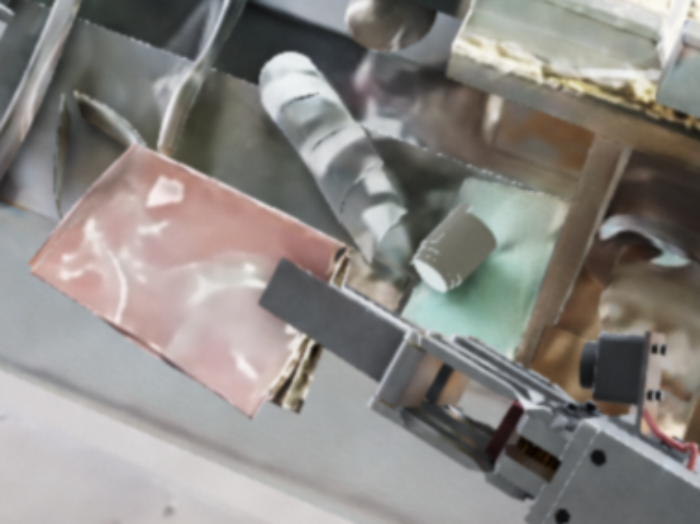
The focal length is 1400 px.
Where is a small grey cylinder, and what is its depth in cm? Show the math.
Pixel: (465, 250)
Endpoints: (422, 279), (483, 222)
Apparent size = sqrt((483 - 422)**2 + (279 - 222)**2) = 83 px
Physical size ~ 5.0 cm
Distance from the camera = focal length * physical size / apparent size = 1400 * 5.0 / 83 = 84.3 cm
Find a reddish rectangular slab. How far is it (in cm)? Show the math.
Pixel: (180, 234)
Endpoints: (152, 355), (253, 198)
Apparent size = sqrt((253 - 152)**2 + (355 - 198)**2) = 187 px
Physical size ~ 7.6 cm
Distance from the camera = focal length * physical size / apparent size = 1400 * 7.6 / 187 = 56.9 cm
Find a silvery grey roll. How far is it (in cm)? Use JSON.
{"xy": [343, 167], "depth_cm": 85.9}
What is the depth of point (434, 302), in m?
0.831
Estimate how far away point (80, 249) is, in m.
0.581
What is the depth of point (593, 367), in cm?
48.4
